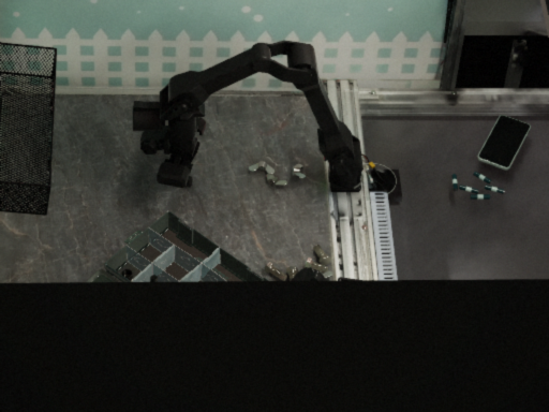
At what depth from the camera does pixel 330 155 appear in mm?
3740

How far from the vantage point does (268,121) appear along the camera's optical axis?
397.0 cm

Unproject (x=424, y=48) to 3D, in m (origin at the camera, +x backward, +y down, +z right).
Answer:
(-4.007, -0.353, 0.336)

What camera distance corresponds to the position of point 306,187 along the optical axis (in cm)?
384.4

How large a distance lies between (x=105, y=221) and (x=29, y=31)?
0.480m

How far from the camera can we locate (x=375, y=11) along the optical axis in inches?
153.97

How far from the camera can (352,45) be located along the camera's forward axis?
398.7 cm

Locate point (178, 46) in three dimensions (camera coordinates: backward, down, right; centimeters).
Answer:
(-396.1, -35.3, -21.3)

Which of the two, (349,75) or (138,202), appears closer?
(138,202)

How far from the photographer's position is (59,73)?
13.162 ft

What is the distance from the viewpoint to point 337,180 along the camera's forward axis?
3824mm

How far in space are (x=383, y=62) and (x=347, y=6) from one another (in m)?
0.197

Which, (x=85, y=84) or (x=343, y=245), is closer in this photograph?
(x=343, y=245)

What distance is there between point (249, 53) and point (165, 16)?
0.393 metres

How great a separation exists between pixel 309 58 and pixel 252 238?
0.422 m

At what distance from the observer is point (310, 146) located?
392.6 centimetres

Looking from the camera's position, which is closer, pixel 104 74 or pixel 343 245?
pixel 343 245
